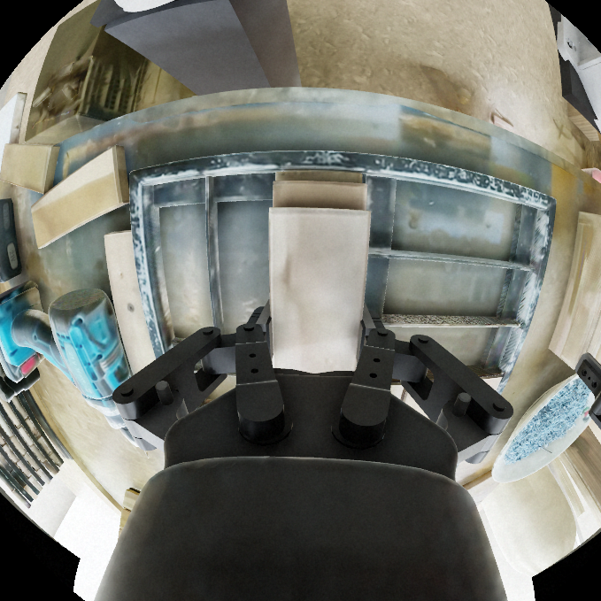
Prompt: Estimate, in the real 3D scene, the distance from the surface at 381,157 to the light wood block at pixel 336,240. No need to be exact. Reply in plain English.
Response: 6 centimeters

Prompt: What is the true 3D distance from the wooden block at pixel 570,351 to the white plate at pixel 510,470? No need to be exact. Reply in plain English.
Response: Somewhere around 21 centimeters.

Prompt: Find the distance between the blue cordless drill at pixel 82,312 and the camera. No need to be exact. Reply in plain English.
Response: About 15 centimeters.

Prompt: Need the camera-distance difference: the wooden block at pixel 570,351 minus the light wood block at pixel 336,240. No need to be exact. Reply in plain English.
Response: About 4 centimeters further away.

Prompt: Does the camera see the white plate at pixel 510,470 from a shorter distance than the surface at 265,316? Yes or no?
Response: No.

